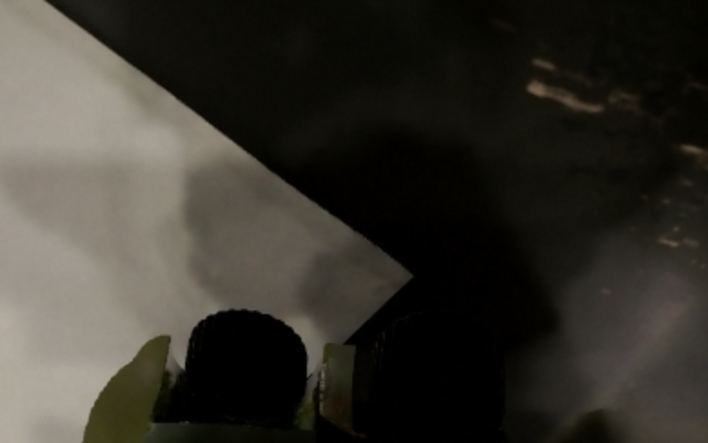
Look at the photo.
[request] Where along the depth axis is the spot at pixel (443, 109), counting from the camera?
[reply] 20.5 cm.
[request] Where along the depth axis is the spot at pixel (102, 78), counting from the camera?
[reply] 19.4 cm.
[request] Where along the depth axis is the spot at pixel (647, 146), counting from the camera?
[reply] 21.3 cm.
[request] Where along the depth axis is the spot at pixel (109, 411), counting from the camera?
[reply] 18.3 cm.
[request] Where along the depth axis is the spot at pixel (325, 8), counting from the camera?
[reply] 19.2 cm.
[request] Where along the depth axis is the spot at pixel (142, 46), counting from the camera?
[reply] 19.3 cm.
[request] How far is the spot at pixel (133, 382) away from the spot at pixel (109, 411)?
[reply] 0.8 cm.
